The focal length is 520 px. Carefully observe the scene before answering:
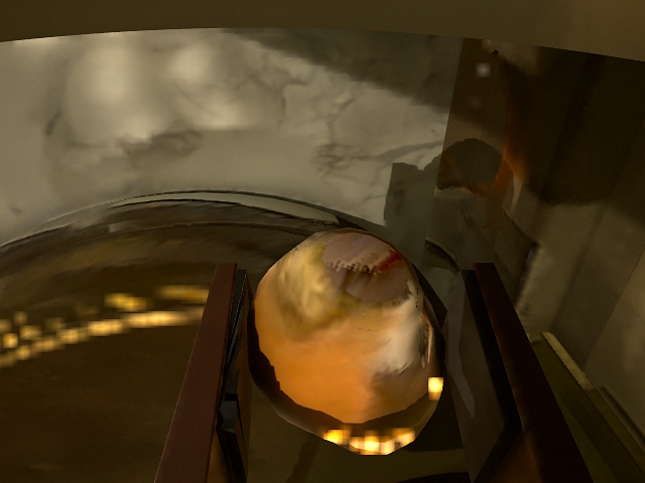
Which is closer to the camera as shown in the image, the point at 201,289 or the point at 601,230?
the point at 201,289

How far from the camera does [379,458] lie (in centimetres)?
23.7

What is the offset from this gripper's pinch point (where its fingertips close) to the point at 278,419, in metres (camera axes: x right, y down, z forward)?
(-0.024, 0.056, 0.086)

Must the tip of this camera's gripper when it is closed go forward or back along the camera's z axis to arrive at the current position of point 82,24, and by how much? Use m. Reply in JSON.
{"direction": "back", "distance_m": 0.103}

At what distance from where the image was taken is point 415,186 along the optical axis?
0.230m

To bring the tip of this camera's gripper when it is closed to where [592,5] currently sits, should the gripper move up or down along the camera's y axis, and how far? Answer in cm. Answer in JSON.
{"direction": "up", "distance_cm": 2.4}

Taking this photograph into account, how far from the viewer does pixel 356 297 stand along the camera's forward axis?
3.56 inches

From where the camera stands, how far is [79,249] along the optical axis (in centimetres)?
17.7

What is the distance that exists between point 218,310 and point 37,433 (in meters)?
0.128

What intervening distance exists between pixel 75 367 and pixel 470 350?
12.9 centimetres

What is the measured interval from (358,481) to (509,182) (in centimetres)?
15.3

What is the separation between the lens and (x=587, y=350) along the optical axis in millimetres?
205

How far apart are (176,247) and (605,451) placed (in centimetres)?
17.1

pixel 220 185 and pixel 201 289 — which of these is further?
pixel 220 185

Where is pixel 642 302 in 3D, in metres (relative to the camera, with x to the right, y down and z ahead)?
(0.107, 0.020, 0.177)

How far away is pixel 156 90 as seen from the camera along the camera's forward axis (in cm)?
18.3

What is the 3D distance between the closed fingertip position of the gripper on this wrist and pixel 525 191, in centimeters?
10.5

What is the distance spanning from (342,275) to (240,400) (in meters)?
0.029

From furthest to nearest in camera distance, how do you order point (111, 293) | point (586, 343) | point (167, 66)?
point (586, 343) > point (167, 66) > point (111, 293)

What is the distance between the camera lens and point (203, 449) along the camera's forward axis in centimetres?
8.1

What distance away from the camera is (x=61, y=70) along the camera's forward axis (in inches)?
6.82

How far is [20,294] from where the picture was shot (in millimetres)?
165

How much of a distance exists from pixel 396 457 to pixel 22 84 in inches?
8.44

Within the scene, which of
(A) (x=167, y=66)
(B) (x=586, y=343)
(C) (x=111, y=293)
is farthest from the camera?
(B) (x=586, y=343)

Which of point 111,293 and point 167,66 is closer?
point 111,293

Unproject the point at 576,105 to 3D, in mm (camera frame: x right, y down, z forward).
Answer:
(79, -42, 164)

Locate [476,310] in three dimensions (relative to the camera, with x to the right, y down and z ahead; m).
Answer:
(0.030, 0.014, 0.103)
